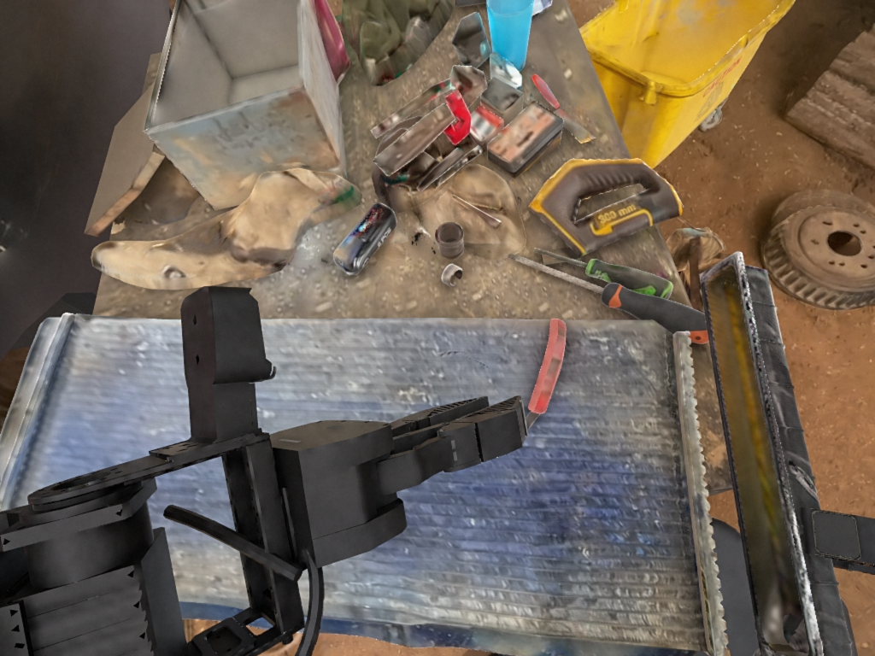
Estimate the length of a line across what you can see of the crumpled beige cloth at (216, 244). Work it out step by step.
Real span ≈ 34.5 cm
Endpoints: (129, 283), (355, 185)
Span in pixels = √((355 − 129)² + (283 − 185)²) = 246 px
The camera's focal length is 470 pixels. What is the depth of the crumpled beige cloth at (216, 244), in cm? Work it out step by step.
Distance = focal length × real span ÷ span in pixels = 470 × 34.5 ÷ 246 = 65.9 cm
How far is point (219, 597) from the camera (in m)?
0.452
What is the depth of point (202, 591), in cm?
45.7
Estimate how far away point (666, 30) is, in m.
1.436
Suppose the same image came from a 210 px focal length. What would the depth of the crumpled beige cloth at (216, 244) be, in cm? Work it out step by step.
Distance = focal length × real span ÷ span in pixels = 210 × 34.5 ÷ 246 = 29.5 cm
